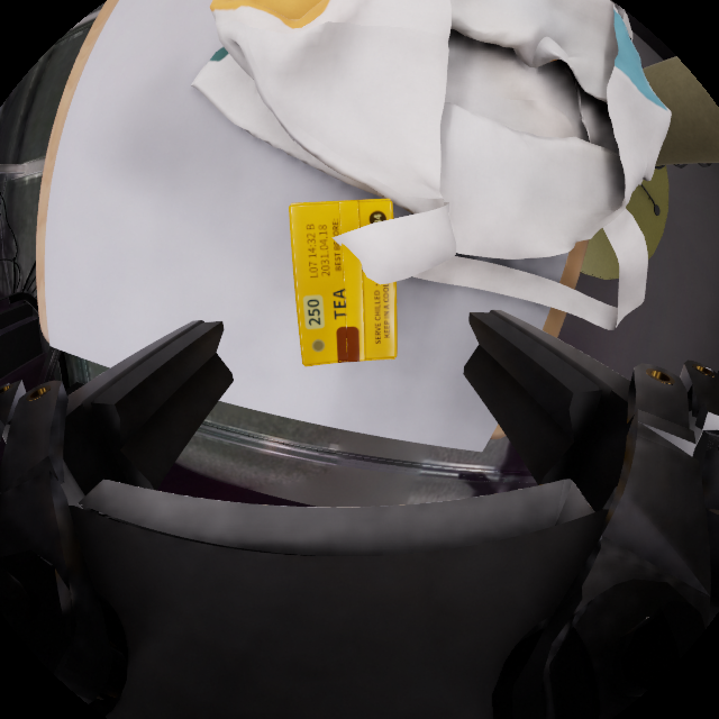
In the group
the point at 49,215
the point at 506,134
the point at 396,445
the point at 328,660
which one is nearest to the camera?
the point at 328,660

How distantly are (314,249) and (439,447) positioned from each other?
1.092 meters

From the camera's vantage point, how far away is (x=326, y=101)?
11.4cm

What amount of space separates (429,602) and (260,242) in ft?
0.741

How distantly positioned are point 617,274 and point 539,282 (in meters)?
0.532

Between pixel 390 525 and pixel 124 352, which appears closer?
pixel 390 525

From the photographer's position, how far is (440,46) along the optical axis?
0.090 m

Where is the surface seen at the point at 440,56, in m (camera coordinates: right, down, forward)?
(0.041, -0.153, 0.094)

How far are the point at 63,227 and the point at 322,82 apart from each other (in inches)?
11.22

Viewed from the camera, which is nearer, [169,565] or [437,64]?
[169,565]

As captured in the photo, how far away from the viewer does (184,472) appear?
1101 millimetres

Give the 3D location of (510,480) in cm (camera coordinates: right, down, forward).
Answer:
(65.2, 52.1, 112.2)

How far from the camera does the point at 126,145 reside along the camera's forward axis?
6.18 inches

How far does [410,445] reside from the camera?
1.072 metres

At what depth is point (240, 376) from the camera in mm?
243

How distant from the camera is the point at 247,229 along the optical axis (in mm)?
197

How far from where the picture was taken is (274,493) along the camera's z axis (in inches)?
45.92
